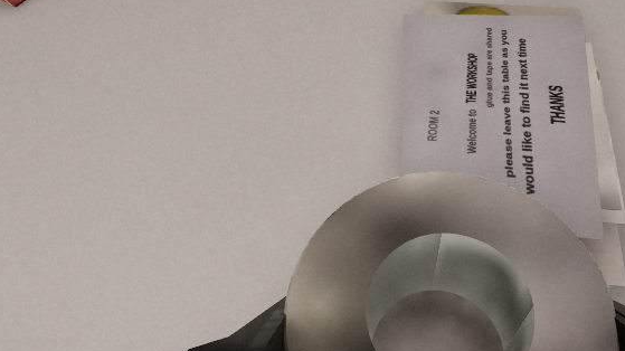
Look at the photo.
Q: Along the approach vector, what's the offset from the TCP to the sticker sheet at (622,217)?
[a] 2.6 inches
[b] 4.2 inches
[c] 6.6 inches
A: [a] 2.6 inches
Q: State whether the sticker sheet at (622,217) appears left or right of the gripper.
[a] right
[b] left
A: [a] right
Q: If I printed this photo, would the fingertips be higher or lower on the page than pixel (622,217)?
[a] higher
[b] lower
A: [b] lower
